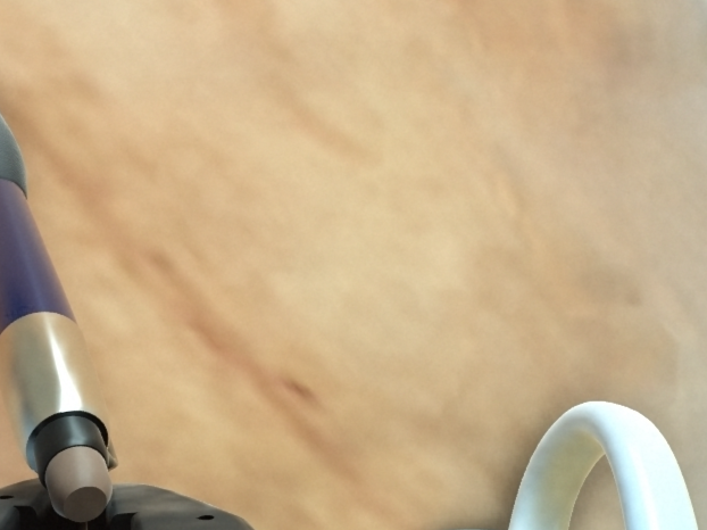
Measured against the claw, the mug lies right.
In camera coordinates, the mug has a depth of eighteen centimetres.
